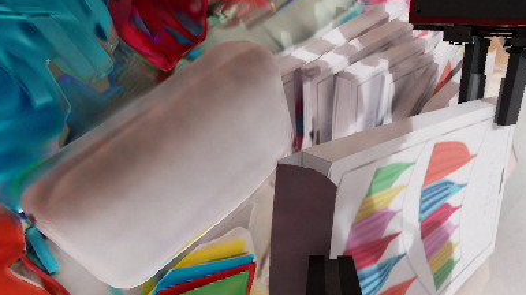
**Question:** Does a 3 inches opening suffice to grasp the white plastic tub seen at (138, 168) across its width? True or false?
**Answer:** False.

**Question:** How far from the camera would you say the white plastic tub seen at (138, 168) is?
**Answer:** 27.6 centimeters.

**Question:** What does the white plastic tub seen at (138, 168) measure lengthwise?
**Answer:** 19.3 centimeters.

